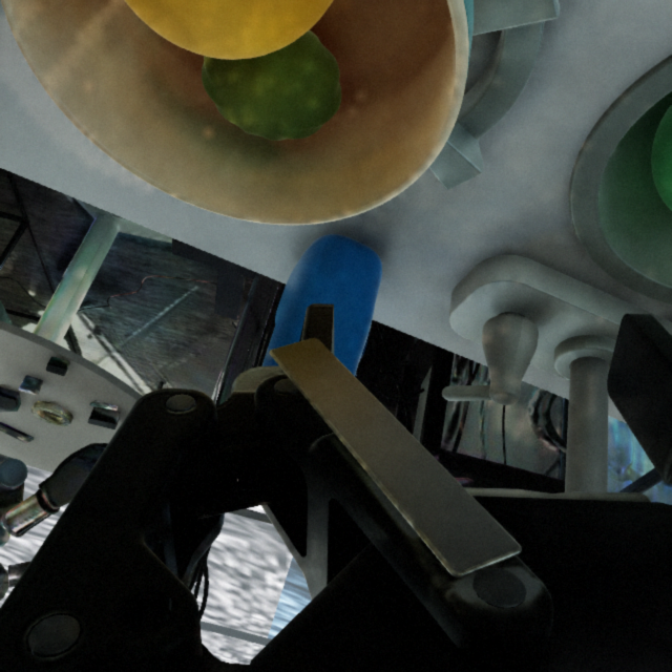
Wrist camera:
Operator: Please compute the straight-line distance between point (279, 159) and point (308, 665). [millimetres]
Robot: 196
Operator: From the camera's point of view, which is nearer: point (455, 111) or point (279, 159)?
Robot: point (455, 111)
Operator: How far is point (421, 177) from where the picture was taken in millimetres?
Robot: 317
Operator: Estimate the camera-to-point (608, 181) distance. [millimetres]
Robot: 322
